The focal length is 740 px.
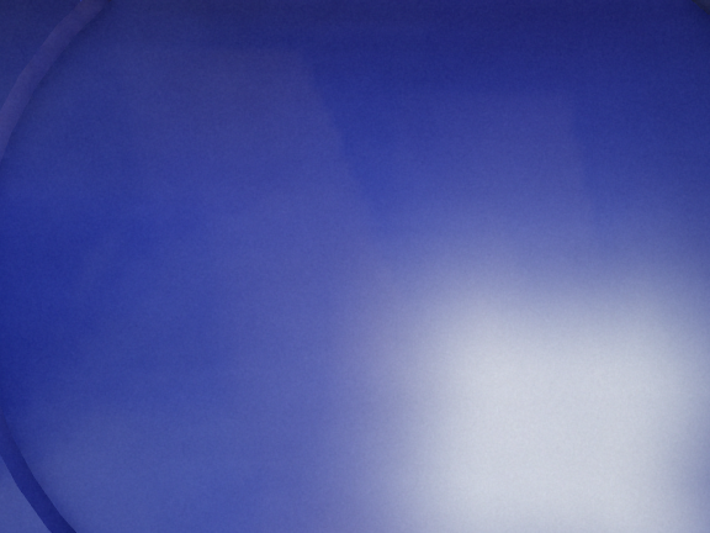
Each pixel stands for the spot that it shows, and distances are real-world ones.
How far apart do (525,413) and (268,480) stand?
0.072ft

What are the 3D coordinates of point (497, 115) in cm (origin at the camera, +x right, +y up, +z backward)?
(1.0, 1.1, -5.1)

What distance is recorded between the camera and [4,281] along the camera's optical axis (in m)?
0.06

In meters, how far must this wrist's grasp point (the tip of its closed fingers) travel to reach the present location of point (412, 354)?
0.02

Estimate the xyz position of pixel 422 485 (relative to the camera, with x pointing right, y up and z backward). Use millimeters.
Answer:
(6, -18, -61)

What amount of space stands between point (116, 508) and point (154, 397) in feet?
0.04

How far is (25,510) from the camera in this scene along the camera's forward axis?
6.4 cm

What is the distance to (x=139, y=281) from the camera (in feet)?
0.19

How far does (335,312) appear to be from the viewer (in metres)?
0.06

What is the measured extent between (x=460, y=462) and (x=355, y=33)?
0.03 m

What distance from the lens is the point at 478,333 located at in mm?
56

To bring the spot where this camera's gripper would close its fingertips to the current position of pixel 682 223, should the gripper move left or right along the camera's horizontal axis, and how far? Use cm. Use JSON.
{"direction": "right", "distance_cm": 2.0}

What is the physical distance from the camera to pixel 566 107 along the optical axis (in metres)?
0.05

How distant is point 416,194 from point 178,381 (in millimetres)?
24

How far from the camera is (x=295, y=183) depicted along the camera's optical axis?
0.175 ft

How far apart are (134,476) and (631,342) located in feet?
0.14

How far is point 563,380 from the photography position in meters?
0.06

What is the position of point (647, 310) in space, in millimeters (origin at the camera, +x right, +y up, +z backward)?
(22, -3, -55)

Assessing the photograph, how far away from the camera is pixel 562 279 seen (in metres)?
0.05

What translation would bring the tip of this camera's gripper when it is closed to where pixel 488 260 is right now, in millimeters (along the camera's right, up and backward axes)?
(6, 7, 21)
